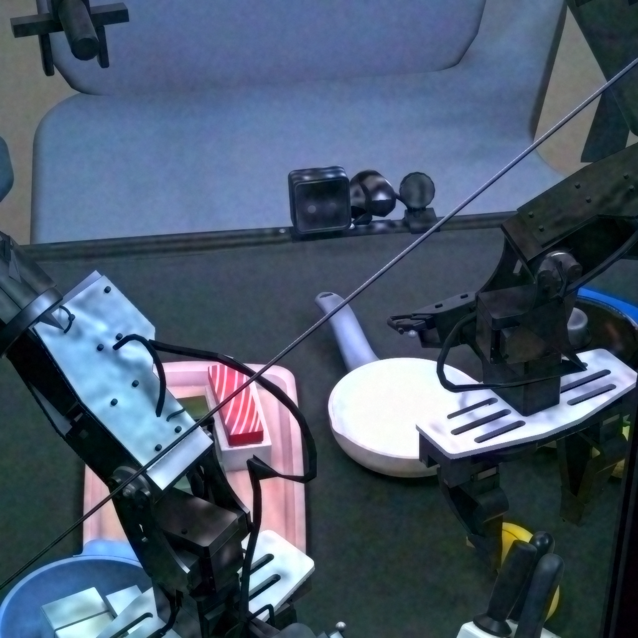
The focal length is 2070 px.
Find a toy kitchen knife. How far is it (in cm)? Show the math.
Pixel: (526, 628)
Edges: (527, 593), (552, 601)
Apparent span = sqrt((552 - 527)^2 + (601 - 593)^2) = 26 px
True span ≈ 1.6 cm
Depth = focal length * true span / apparent span = 2070 * 1.6 / 26 = 127.4 cm
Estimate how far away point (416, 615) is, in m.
1.368
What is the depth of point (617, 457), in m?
1.336
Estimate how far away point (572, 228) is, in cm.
121.6
